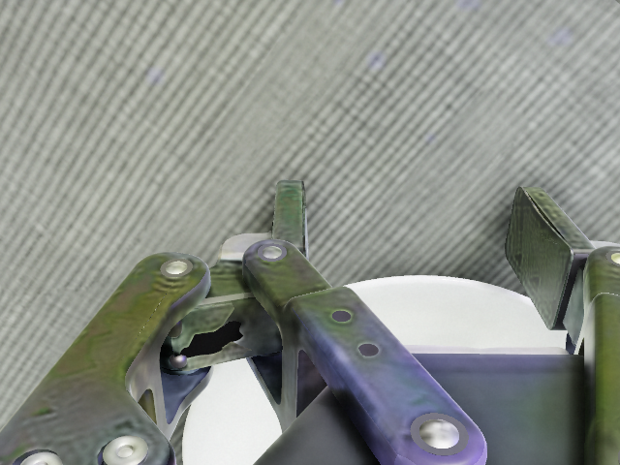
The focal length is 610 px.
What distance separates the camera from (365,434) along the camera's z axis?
7.9cm

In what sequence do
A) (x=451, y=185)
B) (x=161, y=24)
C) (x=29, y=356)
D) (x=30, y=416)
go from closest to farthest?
(x=30, y=416) < (x=161, y=24) < (x=451, y=185) < (x=29, y=356)

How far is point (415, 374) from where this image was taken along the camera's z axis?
84 mm

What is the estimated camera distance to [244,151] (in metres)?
0.161

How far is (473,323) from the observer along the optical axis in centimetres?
17.6

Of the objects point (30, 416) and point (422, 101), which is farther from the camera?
point (422, 101)

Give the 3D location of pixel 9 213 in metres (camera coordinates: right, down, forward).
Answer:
(-0.083, -0.005, 0.168)

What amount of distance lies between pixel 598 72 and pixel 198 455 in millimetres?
162

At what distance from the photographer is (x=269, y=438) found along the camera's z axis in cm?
19.9

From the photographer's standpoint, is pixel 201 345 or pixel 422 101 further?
pixel 422 101

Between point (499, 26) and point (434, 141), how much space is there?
3.2cm

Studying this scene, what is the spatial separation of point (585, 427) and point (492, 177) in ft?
0.310

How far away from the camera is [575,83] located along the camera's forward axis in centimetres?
15.5

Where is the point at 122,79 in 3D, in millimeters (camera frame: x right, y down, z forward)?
(-46, -38, 152)

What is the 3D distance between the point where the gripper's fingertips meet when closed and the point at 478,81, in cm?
3.9

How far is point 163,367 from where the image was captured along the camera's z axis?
12.2 cm

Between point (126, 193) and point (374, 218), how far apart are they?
69mm

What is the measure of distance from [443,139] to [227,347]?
0.265 ft

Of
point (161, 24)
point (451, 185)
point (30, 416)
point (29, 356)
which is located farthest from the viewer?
point (29, 356)

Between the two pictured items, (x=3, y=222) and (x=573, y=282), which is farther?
(x=3, y=222)

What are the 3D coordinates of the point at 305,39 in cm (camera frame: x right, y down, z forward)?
(-0.1, -4.7, 14.8)

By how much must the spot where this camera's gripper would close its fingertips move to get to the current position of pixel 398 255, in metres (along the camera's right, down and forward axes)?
(-0.001, 0.013, 0.006)

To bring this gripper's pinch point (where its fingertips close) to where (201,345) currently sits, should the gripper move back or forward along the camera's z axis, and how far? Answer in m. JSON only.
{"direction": "back", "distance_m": 0.052}

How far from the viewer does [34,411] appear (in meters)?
0.082

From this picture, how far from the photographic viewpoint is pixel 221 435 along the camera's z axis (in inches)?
7.65

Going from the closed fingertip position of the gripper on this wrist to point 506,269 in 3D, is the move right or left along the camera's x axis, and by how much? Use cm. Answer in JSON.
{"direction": "right", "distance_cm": 3.2}
